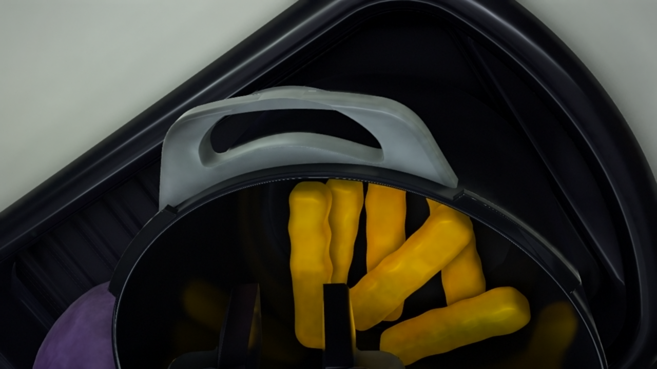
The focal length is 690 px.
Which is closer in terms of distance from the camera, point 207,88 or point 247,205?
point 207,88

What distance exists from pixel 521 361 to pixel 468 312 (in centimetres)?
2.1

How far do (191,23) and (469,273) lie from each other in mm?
120

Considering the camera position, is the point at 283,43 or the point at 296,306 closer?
the point at 283,43

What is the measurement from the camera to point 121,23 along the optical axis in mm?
228

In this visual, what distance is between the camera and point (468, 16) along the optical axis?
174mm

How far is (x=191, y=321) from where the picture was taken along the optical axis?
204mm

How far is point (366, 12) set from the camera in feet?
0.59

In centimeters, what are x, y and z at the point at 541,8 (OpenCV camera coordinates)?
(6.2, -5.1, 20.0)

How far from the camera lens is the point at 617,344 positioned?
0.21 m

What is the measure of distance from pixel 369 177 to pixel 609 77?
0.11 meters

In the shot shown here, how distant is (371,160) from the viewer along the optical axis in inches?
5.24

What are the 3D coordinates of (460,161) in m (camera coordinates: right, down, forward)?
(0.028, -0.005, 0.146)

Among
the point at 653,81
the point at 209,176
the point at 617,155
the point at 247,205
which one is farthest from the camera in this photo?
the point at 247,205

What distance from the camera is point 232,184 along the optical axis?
136 millimetres

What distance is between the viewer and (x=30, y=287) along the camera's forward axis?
10.99 inches

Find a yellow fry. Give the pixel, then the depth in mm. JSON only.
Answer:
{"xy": [308, 315], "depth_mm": 214}

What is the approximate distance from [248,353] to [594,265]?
12.7 centimetres
